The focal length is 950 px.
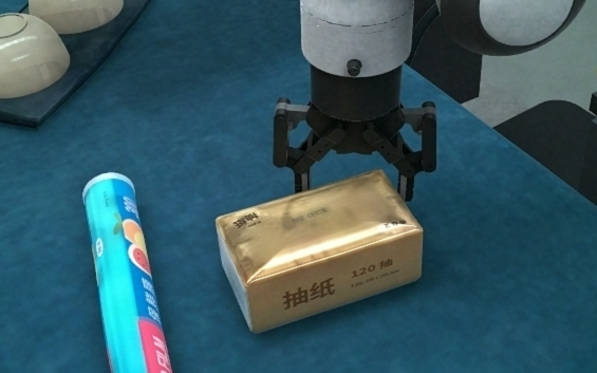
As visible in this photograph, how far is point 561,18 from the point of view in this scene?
0.620m

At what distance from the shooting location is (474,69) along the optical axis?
4.663ft

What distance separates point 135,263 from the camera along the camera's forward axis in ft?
2.694

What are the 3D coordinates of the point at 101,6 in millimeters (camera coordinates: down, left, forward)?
(-221, 242, 1169)

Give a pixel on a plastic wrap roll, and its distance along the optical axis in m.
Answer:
(117, 286), 0.798 m

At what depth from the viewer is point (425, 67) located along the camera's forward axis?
1.367m

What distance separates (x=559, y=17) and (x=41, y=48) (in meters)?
0.649

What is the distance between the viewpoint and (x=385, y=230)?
0.801 metres

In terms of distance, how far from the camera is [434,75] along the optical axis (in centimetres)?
138.7

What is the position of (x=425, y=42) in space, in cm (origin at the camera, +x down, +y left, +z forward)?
(-20.3, -17.9, 133.8)

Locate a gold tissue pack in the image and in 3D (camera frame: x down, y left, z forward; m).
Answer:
[368,248], at (0.052, -0.058, 0.795)

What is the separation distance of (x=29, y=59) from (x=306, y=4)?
465 millimetres

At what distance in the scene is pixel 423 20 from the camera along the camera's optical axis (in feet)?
3.974

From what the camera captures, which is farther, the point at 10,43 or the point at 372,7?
the point at 10,43

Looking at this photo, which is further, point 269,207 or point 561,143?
point 561,143

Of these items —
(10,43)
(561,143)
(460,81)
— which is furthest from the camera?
(561,143)

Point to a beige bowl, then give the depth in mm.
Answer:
[38,61], 1070 mm

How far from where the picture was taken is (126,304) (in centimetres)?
78.2

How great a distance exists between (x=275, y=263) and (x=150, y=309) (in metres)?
0.111

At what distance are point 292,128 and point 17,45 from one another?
41.2 cm
